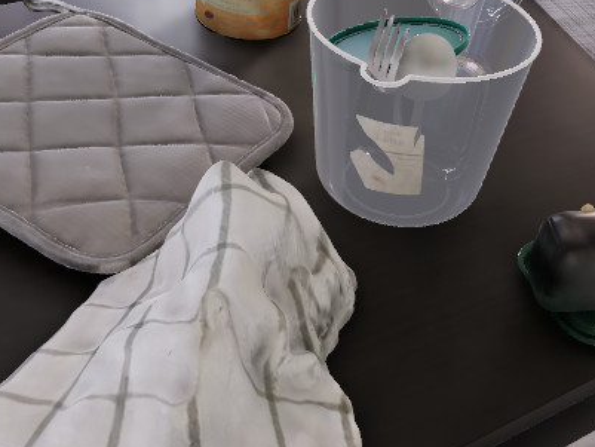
Which is nearer to the camera, would you say: the clear jug at x=422, y=153 or the checked towel at x=143, y=404? Reply in plain English.
Answer:
It's the checked towel.
distance from camera to the silver fork at x=373, y=64? Use inches. Reply in plain English.
Answer:
Around 21 in.
Which is the far one, pixel x=209, y=426 or the grey pot holder at x=25, y=115? Reply in plain English.
Answer:
The grey pot holder at x=25, y=115.
At what distance from the camera does pixel x=315, y=294 appear? Use inches. Reply in plain English.
Answer:
21 in or so.
How far away from the viewer does pixel x=441, y=410 sit? Use inches. Reply in plain English.
Answer:
The camera is 20 in from pixel x=441, y=410.
